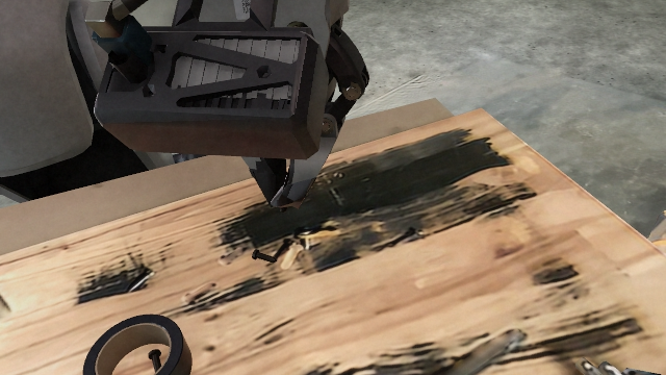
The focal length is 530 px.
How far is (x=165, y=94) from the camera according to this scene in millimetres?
154

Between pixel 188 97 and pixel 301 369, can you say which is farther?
pixel 301 369

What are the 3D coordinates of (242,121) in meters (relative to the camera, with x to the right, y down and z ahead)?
(-0.026, -0.019, 0.149)

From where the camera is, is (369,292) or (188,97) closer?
(188,97)

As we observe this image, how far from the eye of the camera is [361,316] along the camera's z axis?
0.278m

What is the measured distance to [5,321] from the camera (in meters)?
0.300

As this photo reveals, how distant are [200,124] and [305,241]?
18.1 centimetres

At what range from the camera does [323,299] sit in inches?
11.39

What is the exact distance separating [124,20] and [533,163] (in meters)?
0.291

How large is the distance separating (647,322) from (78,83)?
573mm

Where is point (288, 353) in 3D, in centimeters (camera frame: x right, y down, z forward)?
(-2.2, 8.4, 26.5)

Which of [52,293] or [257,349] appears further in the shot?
[52,293]

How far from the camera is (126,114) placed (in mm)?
156

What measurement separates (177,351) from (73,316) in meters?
0.086

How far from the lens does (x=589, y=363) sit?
23.9 cm

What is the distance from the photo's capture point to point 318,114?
16.3 centimetres

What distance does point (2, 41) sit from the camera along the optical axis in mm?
498
